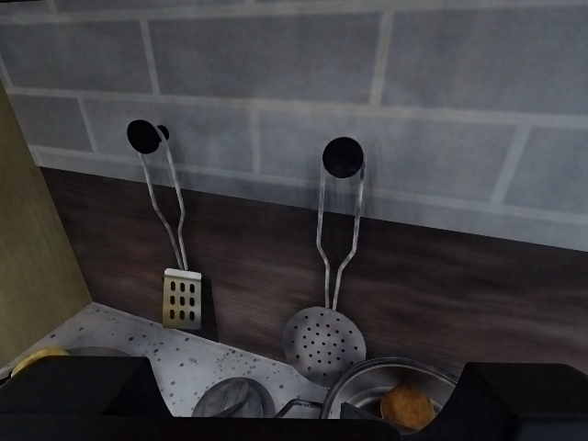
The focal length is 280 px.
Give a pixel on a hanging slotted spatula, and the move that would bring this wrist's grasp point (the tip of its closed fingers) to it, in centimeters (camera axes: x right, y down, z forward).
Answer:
(190, 325), offset (-7.4, -2.0, 5.8)

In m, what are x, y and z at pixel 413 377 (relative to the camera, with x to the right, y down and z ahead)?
(0.072, 0.094, 0.165)

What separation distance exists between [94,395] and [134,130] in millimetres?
135

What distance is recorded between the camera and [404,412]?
0.15m

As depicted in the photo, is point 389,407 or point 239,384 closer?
point 389,407

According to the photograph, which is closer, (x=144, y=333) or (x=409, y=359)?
(x=409, y=359)

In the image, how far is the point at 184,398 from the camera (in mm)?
188

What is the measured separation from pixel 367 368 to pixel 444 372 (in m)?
0.04

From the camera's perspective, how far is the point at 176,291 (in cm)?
19.4

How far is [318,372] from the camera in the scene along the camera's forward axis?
17.9 cm

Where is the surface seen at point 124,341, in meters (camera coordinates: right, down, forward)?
(-0.140, 0.100, 0.228)

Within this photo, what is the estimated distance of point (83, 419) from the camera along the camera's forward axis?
35 mm

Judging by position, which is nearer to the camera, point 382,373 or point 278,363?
point 382,373

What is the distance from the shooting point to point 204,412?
17.0 centimetres

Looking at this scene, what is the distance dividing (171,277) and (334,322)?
0.12m

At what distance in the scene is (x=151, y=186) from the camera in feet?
0.54

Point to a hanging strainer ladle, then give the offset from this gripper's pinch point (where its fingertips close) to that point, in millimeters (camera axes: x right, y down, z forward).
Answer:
(303, 326), offset (6, -26, 40)

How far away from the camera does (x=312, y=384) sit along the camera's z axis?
19.9 cm

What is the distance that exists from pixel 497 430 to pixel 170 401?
0.674ft
